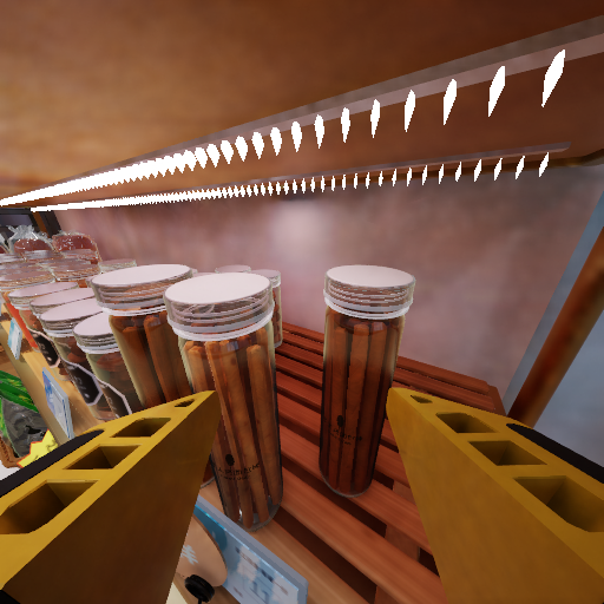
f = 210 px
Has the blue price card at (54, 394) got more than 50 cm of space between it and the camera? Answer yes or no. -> No
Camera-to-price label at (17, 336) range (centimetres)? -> 39.1 cm
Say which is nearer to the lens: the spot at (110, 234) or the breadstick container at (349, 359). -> The breadstick container at (349, 359)
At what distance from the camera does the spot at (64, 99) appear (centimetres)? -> 10.7 cm
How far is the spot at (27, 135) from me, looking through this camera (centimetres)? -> 15.3 cm
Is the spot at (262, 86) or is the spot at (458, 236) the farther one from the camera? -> The spot at (458, 236)
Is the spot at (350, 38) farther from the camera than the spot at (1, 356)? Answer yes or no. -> No
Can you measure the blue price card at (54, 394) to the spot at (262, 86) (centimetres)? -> 39.0 cm
